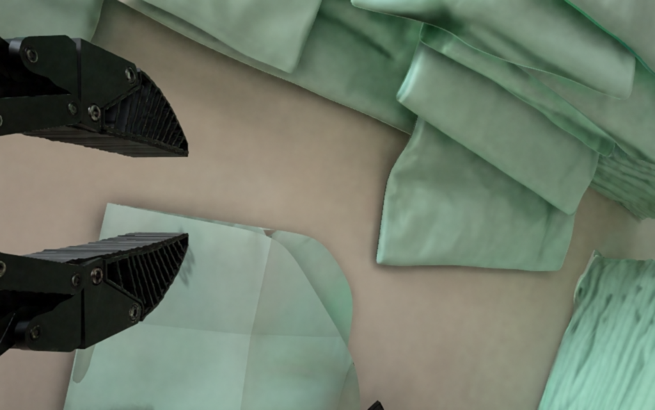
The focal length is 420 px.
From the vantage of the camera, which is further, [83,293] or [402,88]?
[402,88]

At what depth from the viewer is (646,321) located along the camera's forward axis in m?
0.50

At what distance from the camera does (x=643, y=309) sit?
1.661ft

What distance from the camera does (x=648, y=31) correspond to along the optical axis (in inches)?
12.81

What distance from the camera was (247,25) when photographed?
0.26 metres

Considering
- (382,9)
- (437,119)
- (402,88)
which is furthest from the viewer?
(437,119)

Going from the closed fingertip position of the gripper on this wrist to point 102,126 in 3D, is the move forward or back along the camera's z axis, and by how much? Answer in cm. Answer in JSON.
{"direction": "back", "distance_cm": 6.2}

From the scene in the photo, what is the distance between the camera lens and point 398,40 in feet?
1.15

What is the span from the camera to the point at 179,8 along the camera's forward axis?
0.24m

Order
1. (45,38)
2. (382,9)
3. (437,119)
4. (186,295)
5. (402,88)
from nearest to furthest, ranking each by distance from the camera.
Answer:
(45,38) < (186,295) < (382,9) < (402,88) < (437,119)

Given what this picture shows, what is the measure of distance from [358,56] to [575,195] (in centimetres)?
29.4

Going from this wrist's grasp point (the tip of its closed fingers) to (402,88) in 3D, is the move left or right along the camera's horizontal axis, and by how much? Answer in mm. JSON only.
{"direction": "right", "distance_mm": 129}

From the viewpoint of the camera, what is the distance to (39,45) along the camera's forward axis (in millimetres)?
104

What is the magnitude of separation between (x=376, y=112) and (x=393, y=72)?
3.7cm

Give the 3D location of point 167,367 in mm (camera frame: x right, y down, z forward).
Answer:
(-99, 100, 261)

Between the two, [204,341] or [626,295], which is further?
[626,295]

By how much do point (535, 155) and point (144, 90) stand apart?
37.0 centimetres

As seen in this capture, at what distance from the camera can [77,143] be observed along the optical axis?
14.9 cm

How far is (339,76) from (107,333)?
0.26 metres

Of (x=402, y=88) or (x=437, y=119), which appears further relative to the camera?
(x=437, y=119)

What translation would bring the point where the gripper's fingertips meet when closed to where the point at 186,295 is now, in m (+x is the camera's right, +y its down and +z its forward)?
(-0.014, 0.061, 0.076)

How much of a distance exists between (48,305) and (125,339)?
0.16m

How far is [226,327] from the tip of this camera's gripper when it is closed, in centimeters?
11.9

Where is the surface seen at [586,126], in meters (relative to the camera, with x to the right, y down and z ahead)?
(0.253, -0.077, 0.413)

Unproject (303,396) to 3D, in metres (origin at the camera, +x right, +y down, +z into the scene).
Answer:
(-0.017, 0.134, 0.296)

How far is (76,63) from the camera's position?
0.383ft

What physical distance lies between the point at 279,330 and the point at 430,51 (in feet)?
0.75
